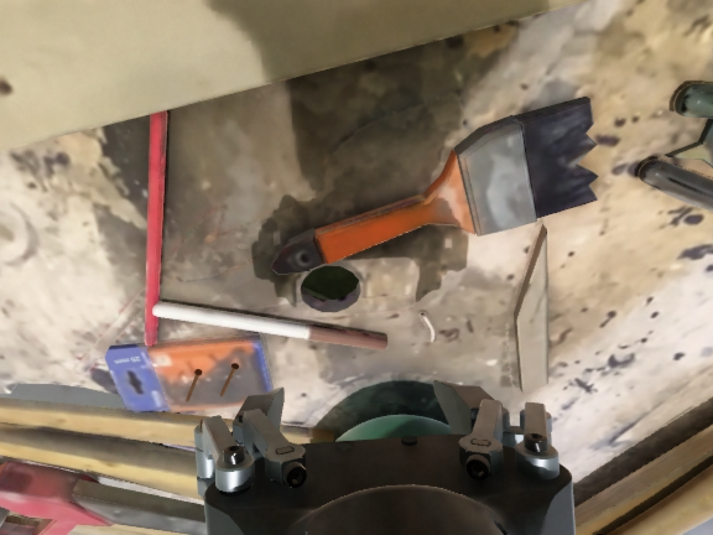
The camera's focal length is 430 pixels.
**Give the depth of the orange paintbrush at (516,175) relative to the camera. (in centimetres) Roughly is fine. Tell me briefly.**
The estimated depth of the orange paintbrush at (516,175) from the camera is 23 cm.

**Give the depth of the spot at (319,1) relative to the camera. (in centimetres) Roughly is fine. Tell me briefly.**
The estimated depth of the spot at (319,1) from the camera is 17 cm.

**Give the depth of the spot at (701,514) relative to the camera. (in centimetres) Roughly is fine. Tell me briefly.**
The estimated depth of the spot at (701,514) from the camera is 34 cm.

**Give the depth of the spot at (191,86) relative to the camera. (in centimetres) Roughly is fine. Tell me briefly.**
The estimated depth of the spot at (191,86) from the camera is 18 cm.

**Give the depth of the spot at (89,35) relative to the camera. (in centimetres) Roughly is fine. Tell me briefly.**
The estimated depth of the spot at (89,35) from the camera is 17 cm.

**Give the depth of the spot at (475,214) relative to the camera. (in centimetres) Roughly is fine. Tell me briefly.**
The estimated depth of the spot at (475,214) from the camera is 25 cm.

